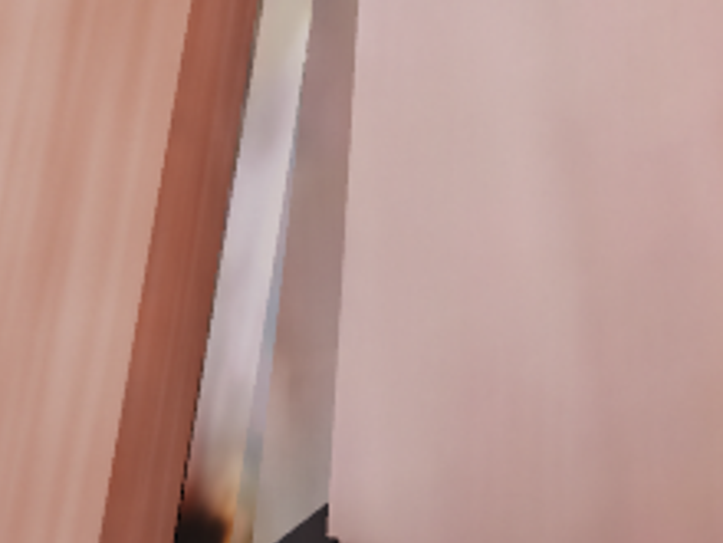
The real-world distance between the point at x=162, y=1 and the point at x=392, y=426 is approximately 2.5 in.
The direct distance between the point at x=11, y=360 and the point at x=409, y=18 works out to 2.4 in.
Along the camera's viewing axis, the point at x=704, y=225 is 4.2 in out.
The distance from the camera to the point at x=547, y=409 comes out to 4.2 in.
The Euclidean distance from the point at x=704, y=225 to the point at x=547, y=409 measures 1.1 in.
